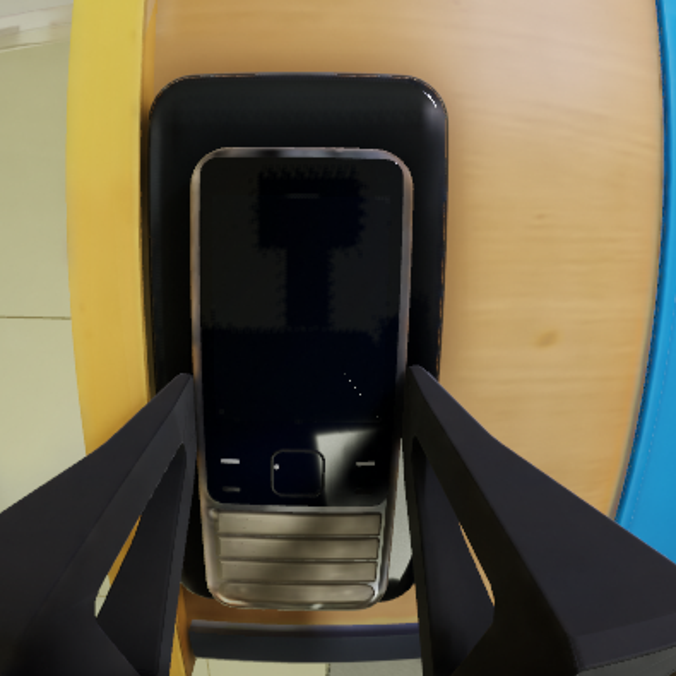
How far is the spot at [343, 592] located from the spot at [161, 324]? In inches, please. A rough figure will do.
3

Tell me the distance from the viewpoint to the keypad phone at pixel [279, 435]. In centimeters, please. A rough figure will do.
11

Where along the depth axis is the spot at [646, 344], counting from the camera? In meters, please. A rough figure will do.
0.14

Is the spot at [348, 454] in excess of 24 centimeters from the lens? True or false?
false

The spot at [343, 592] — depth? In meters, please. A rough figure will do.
0.12

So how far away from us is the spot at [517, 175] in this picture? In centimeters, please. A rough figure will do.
13

